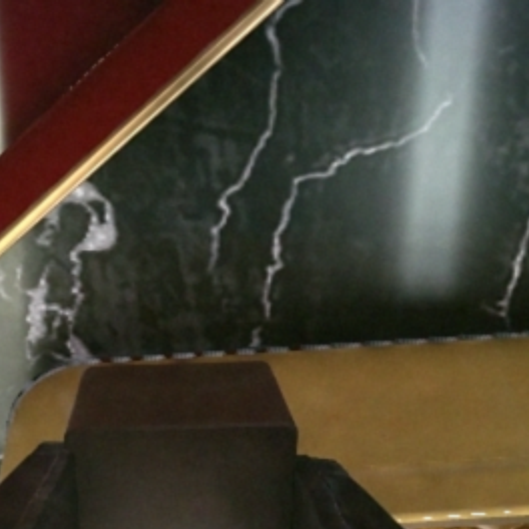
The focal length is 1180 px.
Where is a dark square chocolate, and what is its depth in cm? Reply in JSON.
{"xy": [215, 467], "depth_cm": 14.3}
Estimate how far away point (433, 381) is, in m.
0.230
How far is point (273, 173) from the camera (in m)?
0.226
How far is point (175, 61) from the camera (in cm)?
19.5
